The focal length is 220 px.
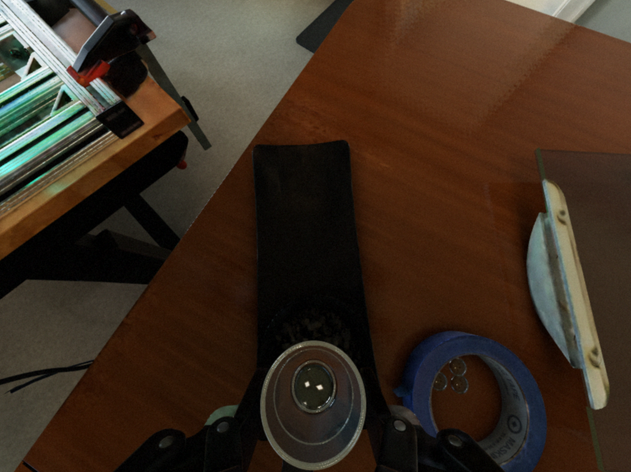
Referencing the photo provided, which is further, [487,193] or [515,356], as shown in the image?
[487,193]

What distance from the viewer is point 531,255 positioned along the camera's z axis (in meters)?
0.225

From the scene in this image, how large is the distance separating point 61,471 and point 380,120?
0.462 meters

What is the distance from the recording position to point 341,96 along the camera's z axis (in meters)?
0.292

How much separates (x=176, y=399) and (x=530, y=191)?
427 mm

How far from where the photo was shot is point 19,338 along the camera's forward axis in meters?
0.918

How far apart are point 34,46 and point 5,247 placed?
27.1 cm

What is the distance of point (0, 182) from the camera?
260 millimetres

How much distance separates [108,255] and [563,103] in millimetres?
770

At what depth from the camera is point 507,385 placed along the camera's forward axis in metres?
0.192

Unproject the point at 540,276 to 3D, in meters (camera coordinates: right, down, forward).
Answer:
(0.220, 0.040, 0.215)

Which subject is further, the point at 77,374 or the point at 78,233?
the point at 77,374

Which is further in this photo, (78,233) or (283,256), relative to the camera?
(78,233)

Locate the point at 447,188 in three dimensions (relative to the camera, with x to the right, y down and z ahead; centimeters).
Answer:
(15.2, -5.5, 25.7)

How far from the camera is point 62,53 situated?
12.04 inches

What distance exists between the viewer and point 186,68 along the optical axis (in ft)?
4.262

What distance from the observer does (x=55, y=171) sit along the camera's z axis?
289 mm

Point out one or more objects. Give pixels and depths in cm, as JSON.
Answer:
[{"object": "blue tape roll", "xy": [516, 432], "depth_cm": 17.8}, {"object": "clear cup", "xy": [298, 397], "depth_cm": 15.3}]
